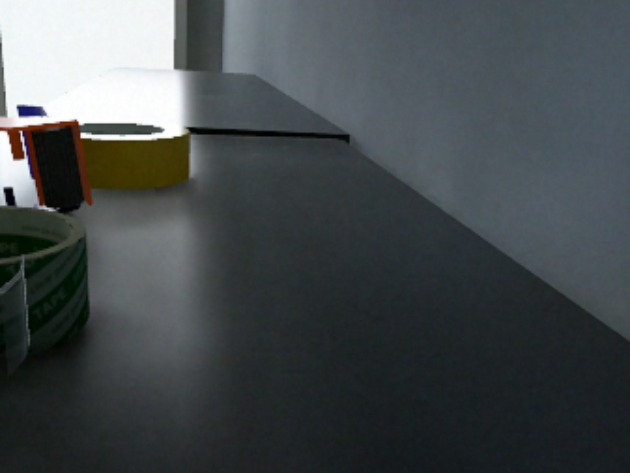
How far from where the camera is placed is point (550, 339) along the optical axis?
29.8 cm

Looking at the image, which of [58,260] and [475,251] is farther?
[475,251]

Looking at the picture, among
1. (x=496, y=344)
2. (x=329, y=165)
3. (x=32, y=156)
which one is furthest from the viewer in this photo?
(x=329, y=165)

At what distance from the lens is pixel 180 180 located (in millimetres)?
546

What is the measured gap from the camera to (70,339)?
260mm

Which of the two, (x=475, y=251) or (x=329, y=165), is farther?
(x=329, y=165)

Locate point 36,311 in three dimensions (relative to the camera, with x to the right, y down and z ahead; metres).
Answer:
(-0.101, 0.027, 0.242)

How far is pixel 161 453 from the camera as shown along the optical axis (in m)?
0.193

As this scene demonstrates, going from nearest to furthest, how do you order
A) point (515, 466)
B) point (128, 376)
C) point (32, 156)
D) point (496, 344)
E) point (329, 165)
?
point (515, 466) < point (128, 376) < point (496, 344) < point (32, 156) < point (329, 165)

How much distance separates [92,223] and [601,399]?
29.9cm

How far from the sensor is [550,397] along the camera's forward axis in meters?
0.247

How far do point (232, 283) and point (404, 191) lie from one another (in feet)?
0.879

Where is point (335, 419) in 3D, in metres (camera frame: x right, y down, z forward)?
(0.006, 0.059, 0.220)

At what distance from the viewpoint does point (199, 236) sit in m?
0.408

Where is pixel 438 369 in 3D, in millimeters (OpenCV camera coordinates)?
(46, 50, 261)

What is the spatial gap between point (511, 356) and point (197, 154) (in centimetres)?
46.8

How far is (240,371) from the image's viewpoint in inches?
9.70

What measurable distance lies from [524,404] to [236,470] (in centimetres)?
10.7

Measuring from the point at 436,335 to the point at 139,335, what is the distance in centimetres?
12.2

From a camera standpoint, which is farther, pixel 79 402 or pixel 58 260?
pixel 58 260

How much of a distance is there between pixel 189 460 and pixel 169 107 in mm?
867

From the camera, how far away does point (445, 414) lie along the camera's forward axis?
229 mm

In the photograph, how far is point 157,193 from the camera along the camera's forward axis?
0.510m
